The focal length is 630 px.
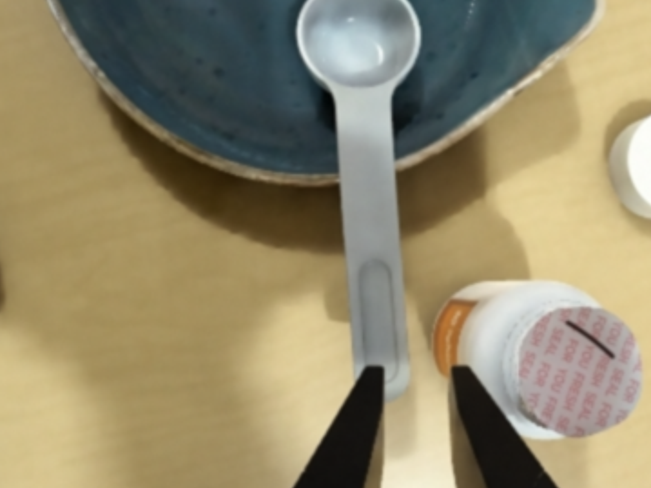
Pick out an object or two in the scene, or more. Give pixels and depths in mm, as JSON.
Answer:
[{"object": "grey spoon", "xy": [359, 28], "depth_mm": 245}]

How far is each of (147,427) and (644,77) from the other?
25.3 centimetres

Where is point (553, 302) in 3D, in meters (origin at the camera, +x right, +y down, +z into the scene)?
(0.068, 0.017, 0.179)

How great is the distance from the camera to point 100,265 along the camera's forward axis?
251mm

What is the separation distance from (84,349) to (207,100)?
0.105m

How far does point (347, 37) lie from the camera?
24.5 centimetres

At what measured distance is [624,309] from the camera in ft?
0.844

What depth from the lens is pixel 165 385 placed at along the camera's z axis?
0.249m

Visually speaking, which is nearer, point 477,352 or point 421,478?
point 477,352

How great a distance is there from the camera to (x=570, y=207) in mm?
259

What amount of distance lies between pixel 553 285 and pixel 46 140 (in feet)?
0.640

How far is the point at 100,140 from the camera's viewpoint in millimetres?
254

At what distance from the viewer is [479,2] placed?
0.249m

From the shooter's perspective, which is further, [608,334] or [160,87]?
[160,87]

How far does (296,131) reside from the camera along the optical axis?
24.4cm

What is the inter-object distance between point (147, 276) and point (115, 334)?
25mm

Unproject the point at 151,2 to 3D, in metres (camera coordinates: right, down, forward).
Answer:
(-0.064, -0.090, 0.245)
